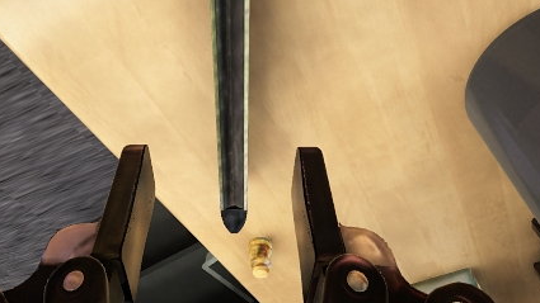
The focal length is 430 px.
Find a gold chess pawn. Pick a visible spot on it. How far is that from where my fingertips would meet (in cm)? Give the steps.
Where the fingertips would meet: at (221, 163), depth: about 13.1 cm
Gold chess pawn: at (259, 270), depth: about 29.4 cm
Ahead = object depth - fingertip depth = 29.4 - 13.1 = 16.3 cm
Right of the fingertips: about 2.2 cm
Down from the fingertips: about 9.7 cm
Total distance = sqrt(ahead^2 + right^2 + down^2) = sqrt(16.3^2 + 2.2^2 + 9.7^2) = 19.1 cm
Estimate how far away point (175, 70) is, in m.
0.22
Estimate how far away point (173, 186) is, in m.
0.28
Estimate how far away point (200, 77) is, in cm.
22.6
